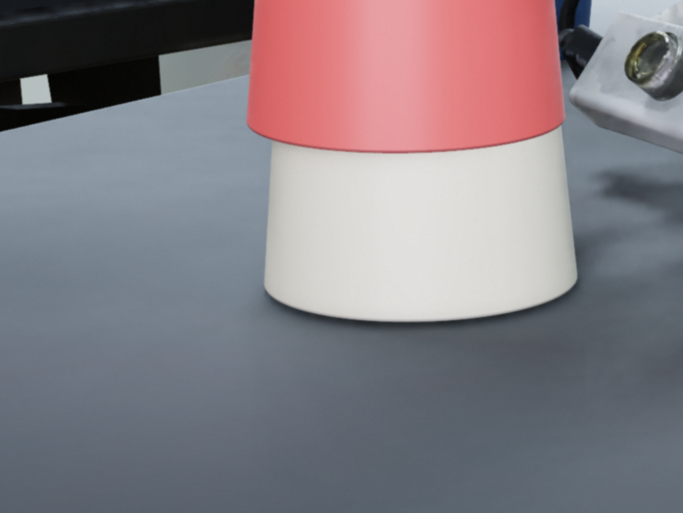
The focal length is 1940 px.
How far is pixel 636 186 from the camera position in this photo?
0.66 meters

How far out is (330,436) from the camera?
42.5 cm

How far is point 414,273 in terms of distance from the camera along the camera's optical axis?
50.4cm

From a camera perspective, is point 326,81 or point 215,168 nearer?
point 326,81

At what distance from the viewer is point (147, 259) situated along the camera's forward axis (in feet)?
1.93

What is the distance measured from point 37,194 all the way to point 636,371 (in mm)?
289

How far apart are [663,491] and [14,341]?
193 millimetres

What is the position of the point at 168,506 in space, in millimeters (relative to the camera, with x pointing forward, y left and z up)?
(388, 35, -50)

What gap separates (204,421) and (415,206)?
0.10m

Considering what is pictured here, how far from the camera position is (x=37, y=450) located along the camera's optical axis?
1.387ft

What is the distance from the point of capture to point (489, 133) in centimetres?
50.1

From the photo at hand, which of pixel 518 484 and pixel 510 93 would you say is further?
pixel 510 93

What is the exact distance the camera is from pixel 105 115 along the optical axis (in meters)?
0.84

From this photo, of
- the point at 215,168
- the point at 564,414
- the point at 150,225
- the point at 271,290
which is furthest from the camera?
the point at 215,168

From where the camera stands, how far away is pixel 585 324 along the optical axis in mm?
503

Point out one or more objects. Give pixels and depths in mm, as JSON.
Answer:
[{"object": "white cup", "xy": [436, 214], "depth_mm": 502}]

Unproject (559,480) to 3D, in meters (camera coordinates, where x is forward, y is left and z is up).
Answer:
(0.394, -0.044, -0.045)

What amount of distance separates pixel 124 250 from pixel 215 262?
3.4 centimetres
